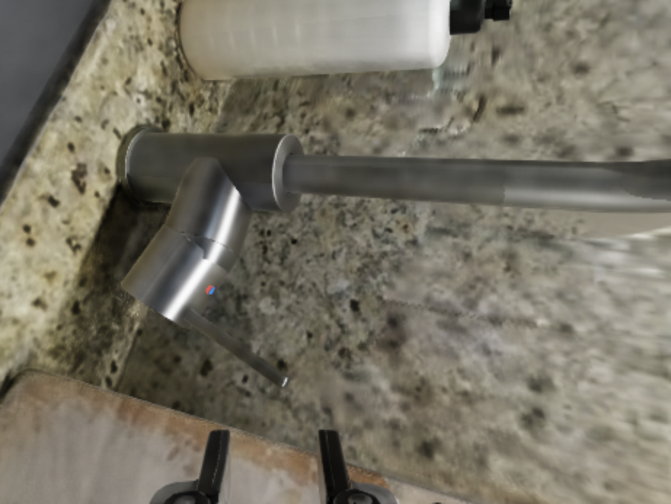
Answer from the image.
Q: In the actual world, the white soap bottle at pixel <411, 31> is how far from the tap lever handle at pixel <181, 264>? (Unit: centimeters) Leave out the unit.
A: 17.9
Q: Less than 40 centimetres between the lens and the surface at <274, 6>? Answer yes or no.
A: Yes
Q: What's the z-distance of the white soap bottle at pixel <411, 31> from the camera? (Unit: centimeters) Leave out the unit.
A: 25.8
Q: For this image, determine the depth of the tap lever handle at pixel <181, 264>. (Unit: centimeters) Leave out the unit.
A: 23.3
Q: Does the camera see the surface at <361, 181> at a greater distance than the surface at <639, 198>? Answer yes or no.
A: Yes
